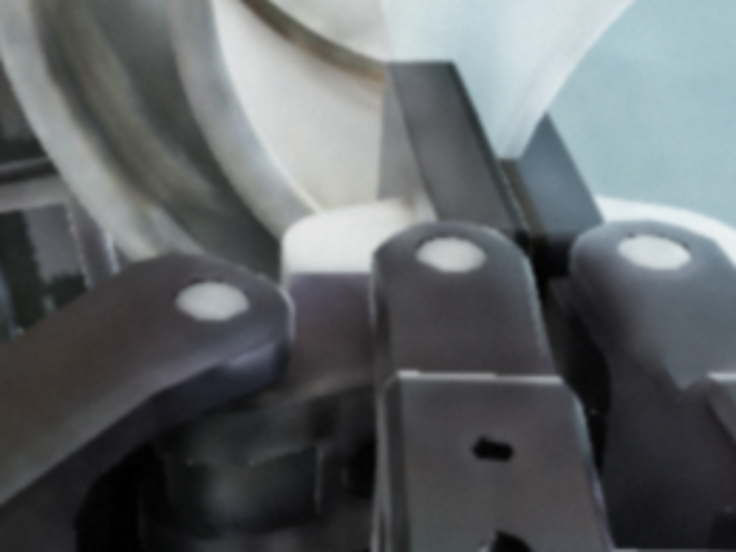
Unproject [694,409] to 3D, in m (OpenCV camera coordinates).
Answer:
(0.020, 0.008, 0.108)

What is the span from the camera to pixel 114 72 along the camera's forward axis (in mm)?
274

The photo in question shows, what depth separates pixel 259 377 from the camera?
0.118 metres

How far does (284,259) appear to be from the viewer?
13.8 centimetres

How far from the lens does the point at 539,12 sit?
0.494ft

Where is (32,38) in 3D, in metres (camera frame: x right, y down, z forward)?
(-0.049, -0.035, 0.244)

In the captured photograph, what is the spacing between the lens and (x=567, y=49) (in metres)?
0.143

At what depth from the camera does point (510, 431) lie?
0.333 ft

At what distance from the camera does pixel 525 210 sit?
140 millimetres

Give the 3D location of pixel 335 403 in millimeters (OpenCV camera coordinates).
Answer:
(-2, 9, 122)

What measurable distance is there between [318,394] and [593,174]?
0.119m

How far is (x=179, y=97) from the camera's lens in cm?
29.6

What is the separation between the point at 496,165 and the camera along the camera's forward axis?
147 millimetres
